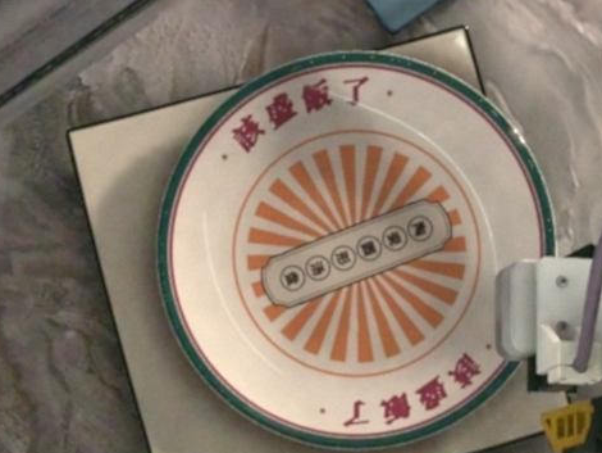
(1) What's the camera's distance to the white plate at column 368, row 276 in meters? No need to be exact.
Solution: approximately 2.4m
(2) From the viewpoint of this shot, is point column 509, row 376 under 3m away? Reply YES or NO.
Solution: YES
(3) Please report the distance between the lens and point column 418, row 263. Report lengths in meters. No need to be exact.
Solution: approximately 2.4m
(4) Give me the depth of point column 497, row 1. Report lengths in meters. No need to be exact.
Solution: approximately 2.4m
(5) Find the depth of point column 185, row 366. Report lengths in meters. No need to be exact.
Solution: approximately 2.4m
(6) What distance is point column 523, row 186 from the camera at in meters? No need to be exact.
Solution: approximately 2.4m
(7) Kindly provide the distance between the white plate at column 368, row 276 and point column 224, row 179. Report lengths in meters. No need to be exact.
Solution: approximately 0.1m
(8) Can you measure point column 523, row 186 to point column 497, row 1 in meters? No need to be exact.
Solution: approximately 0.1m
